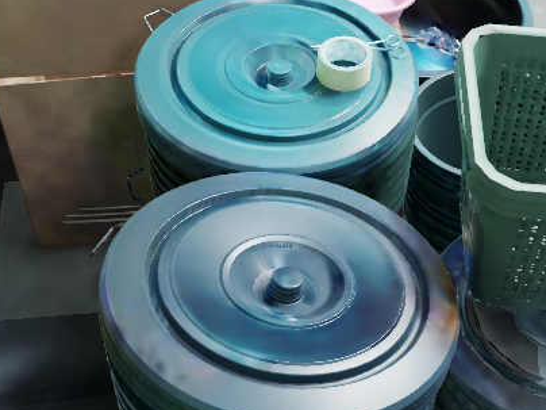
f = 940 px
1. Give the depth of the slate lidded bin at (x=335, y=375) relative to the camera.
About 1.19 m.
2. Give the depth of the pale yellow tape roll at (x=335, y=73) relative to the camera.
About 1.60 m.
3. Give the depth of the teal dustbin lid at (x=183, y=102) relative to the camera.
About 1.62 m.
4. Give the depth of point (x=172, y=379) relative to the camera.
About 1.15 m.
